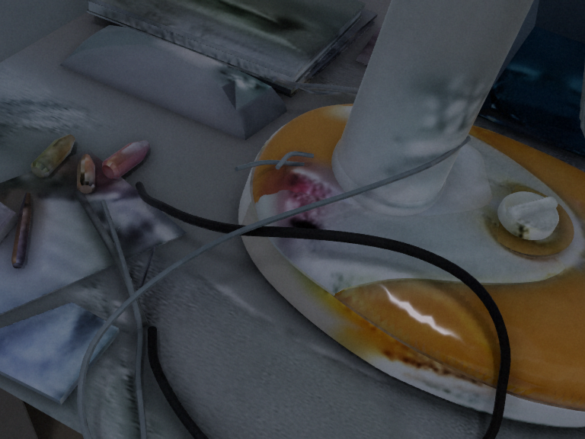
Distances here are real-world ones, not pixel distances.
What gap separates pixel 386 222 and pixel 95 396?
19.3cm

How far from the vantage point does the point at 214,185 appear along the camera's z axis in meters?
0.443

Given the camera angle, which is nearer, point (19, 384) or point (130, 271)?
point (19, 384)

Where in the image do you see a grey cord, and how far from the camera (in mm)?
(356, 191), 322 mm

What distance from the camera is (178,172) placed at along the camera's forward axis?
1.466 feet

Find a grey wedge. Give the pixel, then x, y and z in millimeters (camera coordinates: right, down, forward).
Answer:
(234, 97), at (-47, -100, 484)

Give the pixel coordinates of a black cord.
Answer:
(428, 254)

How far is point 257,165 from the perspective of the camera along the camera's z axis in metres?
0.374

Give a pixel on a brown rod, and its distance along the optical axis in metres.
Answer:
(23,212), 0.386 metres

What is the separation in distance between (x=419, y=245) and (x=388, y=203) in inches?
1.24

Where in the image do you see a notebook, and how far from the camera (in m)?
(359, 30), 0.611 m

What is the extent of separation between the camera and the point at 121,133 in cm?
46.6

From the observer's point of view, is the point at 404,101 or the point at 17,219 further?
the point at 17,219

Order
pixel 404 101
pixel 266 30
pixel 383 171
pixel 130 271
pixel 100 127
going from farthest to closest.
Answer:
pixel 266 30 > pixel 100 127 > pixel 130 271 > pixel 383 171 > pixel 404 101

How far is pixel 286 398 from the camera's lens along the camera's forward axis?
1.108 ft

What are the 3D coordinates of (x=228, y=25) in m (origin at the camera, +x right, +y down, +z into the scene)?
(-0.059, -0.177, 0.541)

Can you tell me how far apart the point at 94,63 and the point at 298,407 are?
0.336 metres

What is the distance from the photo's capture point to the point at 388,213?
36.3 centimetres

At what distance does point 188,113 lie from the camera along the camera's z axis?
19.30 inches

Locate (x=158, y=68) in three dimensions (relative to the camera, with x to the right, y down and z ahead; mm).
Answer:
(-111, -124, 490)

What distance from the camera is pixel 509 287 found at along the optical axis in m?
0.347

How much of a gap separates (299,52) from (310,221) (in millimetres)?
228
